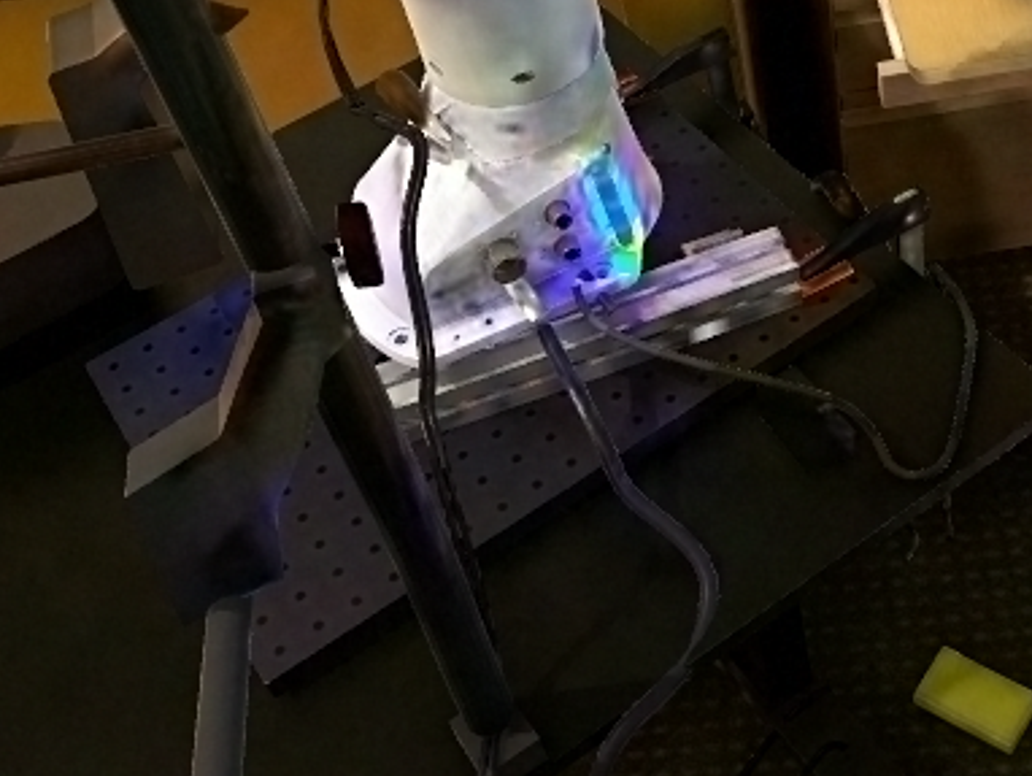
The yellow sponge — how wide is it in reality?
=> Close to 0.07 m.
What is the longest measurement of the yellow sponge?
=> close to 0.11 m
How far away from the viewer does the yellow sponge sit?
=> I'd say 1.63 m.
